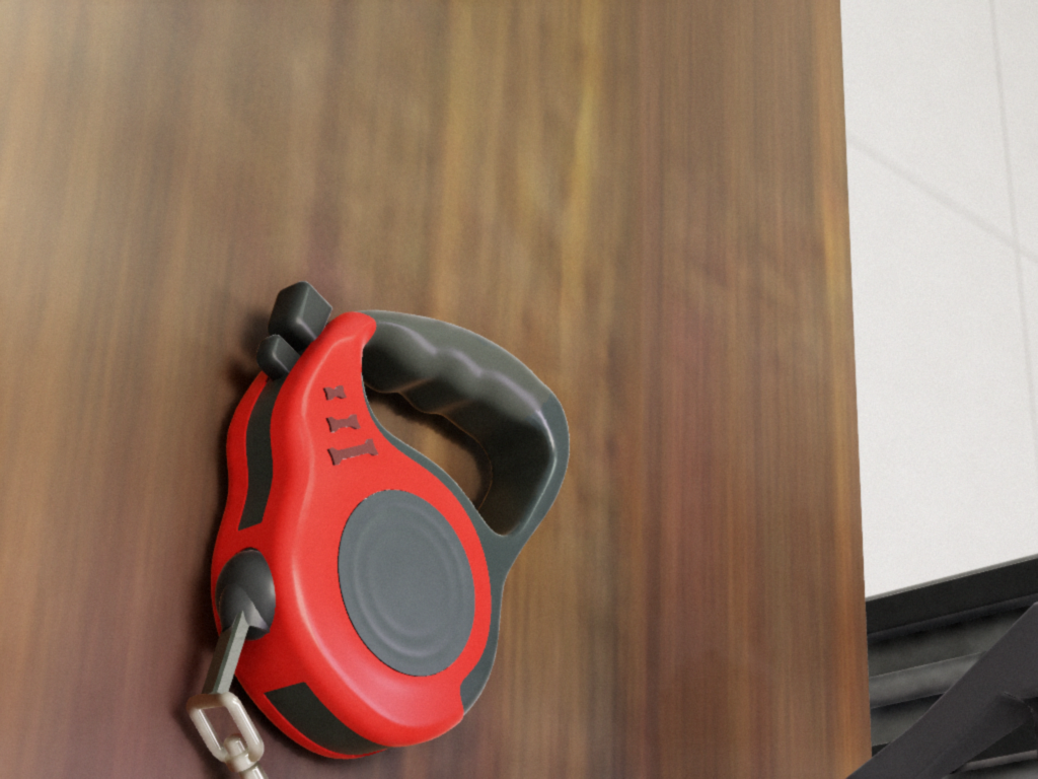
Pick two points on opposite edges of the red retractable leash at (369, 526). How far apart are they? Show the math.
True span ≈ 11.6 cm
Endpoints: (292, 739), (444, 321)
Span in pixels = √((444 - 292)² + (739 - 321)²) = 445 px
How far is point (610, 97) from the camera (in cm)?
68.7
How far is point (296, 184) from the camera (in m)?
0.566
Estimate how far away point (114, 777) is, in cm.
46.9
